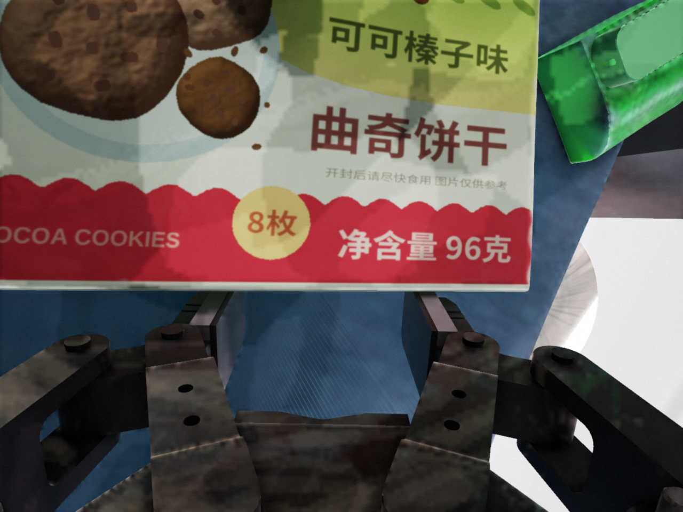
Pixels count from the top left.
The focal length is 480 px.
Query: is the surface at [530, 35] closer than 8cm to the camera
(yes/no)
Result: No
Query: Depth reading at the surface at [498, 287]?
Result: 14.2cm
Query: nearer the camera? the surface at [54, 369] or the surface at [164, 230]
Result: The surface at [54, 369]
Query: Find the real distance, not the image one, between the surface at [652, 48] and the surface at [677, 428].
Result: 20.7cm
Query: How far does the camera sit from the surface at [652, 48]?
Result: 22.3cm
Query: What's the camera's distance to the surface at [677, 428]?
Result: 8.4cm
